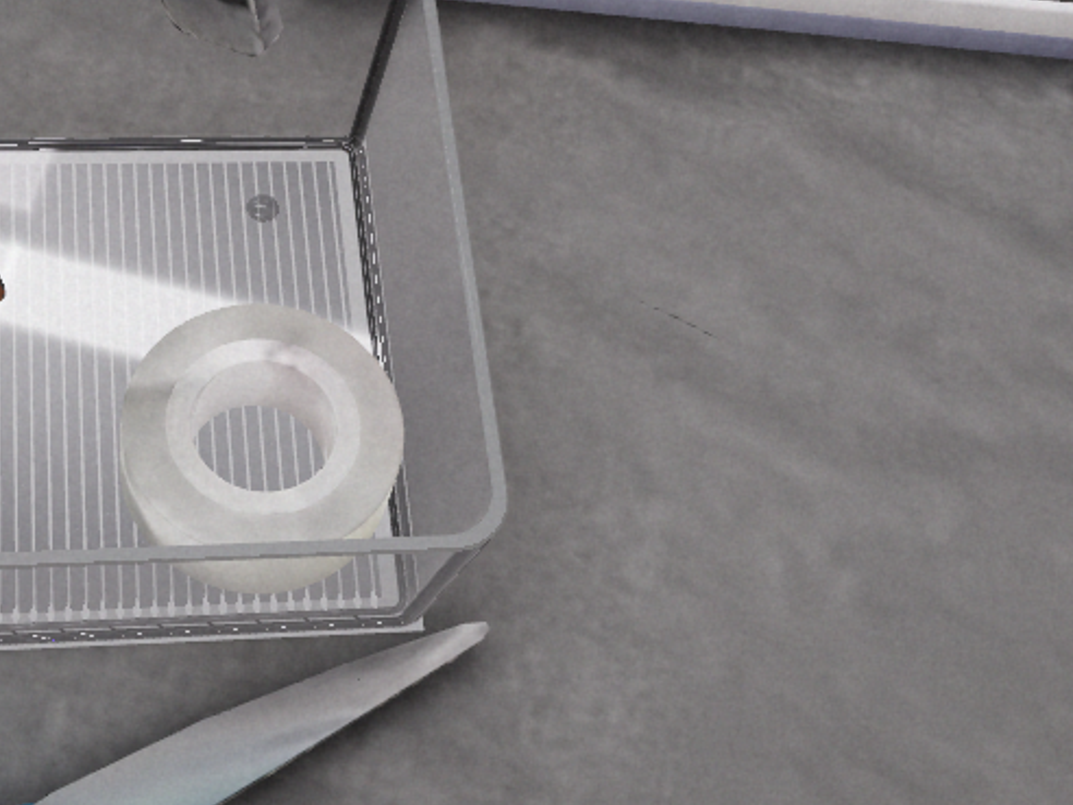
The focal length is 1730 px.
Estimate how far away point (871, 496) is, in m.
0.358
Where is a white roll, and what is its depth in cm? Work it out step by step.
Pixel: (358, 411)
Opposite edges: (120, 428), (403, 417)
Apparent size = √((403 - 120)² + (428 - 417)²) = 283 px
Real size ≈ 5.3 cm
Depth = focal length × real size / apparent size = 1730 × 5.3 / 283 = 32.4 cm
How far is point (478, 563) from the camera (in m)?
0.342
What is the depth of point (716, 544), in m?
0.349
